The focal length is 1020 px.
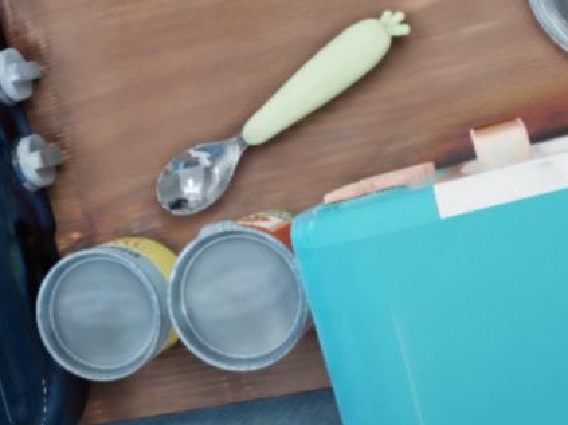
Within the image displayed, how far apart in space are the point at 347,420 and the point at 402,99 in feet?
0.595

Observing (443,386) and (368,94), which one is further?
(368,94)

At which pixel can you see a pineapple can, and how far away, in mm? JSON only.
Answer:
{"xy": [91, 319], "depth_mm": 509}

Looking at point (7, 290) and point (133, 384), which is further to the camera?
point (133, 384)

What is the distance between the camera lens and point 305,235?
39.3 centimetres

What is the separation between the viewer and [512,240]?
360 mm

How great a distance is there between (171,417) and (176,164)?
16.3cm

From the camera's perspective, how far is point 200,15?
53.3cm

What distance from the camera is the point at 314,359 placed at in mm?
538

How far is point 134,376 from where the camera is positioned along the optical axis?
0.560 meters

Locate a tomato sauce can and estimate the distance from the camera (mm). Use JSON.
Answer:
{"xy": [214, 313], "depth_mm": 467}

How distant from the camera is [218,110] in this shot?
536 millimetres

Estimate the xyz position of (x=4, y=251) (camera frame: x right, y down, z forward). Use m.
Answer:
(-0.145, 0.020, 0.523)

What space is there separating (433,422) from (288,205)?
186 mm

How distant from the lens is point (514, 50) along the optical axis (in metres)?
0.502

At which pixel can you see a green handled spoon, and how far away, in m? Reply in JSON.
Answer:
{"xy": [188, 187], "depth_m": 0.536}

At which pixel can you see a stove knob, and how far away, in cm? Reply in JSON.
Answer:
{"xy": [10, 61], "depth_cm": 53.2}

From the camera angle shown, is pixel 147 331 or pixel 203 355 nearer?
pixel 203 355

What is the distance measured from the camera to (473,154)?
1.675 feet

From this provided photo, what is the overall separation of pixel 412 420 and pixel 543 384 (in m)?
0.048

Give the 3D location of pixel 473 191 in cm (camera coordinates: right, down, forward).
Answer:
(6.6, -0.8, 36.2)
